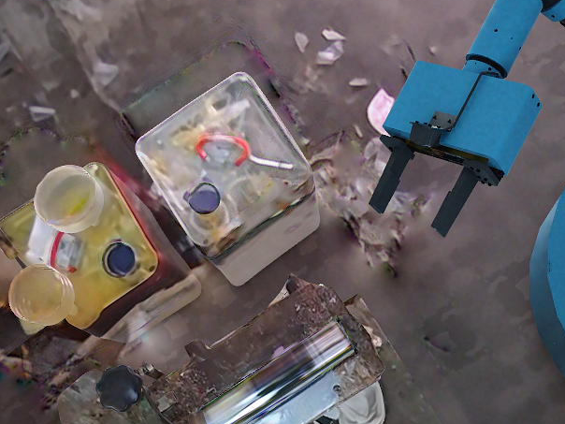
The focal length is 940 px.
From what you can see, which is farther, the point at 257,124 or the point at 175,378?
the point at 257,124

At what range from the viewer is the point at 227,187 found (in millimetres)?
1608

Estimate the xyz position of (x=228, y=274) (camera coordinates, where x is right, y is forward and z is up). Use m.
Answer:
(-0.103, 1.798, -0.120)

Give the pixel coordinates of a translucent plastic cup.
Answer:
(66, 205)

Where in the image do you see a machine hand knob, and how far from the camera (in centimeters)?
(122, 391), 89.6 centimeters

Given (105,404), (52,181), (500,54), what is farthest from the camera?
(52,181)

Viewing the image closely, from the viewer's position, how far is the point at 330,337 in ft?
3.096

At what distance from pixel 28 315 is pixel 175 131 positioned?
0.404 meters

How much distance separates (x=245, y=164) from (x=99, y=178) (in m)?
0.258

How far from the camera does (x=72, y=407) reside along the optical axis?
0.994 m

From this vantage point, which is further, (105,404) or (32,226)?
(32,226)

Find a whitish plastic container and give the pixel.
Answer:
(256, 204)

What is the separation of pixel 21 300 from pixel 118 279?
0.170 metres

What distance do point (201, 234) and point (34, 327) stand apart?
531mm

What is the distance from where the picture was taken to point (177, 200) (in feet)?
5.267

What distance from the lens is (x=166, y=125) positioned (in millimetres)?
1648

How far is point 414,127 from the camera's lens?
3.083 feet

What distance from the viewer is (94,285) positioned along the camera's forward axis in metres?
1.601

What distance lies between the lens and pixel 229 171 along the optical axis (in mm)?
1619

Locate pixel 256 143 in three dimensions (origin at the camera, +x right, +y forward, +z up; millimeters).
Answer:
(-45, 1623, 118)
